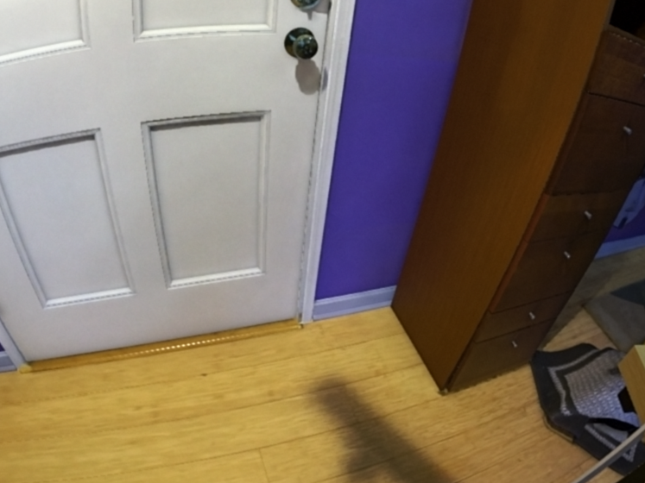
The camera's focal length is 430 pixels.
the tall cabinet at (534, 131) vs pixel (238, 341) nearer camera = tall cabinet at (534, 131)
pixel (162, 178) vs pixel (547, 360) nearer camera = pixel (162, 178)
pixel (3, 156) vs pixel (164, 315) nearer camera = pixel (3, 156)
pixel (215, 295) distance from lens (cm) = 123
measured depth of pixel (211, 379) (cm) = 121
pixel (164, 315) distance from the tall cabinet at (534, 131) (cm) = 110
